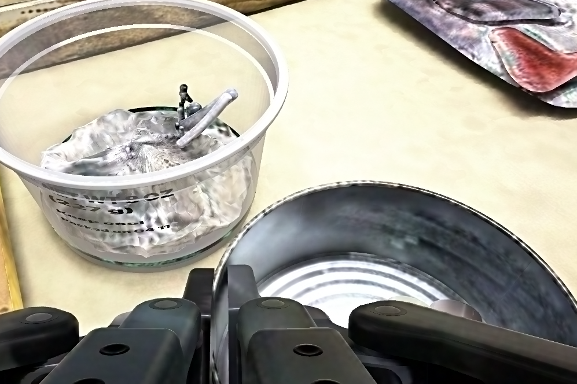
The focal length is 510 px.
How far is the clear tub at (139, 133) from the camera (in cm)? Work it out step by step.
Physical span ≈ 12.0 cm
Opposite edges: (54, 9), (242, 224)
Span in the image = √((242 − 54)² + (224 − 9)²) = 286 px
Depth = focal length × physical span / span in the image = 510 × 12.0 / 286 = 21.4 cm
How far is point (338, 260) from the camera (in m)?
0.16
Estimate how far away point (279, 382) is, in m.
0.05
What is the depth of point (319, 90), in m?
0.29
